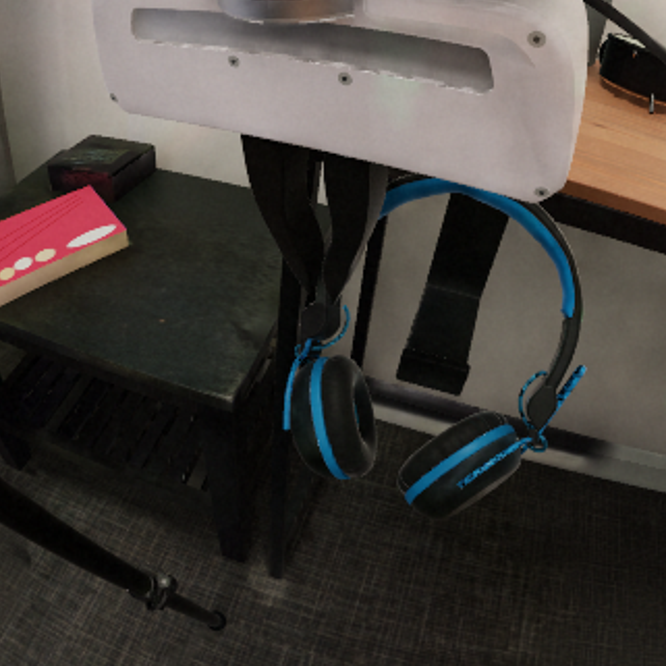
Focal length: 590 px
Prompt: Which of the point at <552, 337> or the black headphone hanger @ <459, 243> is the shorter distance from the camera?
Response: the black headphone hanger @ <459, 243>

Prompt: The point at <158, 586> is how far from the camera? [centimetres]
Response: 50.8 cm

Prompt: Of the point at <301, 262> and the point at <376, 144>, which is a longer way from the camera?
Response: the point at <301, 262>

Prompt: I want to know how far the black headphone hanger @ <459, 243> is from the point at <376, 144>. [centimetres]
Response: 18.3 cm

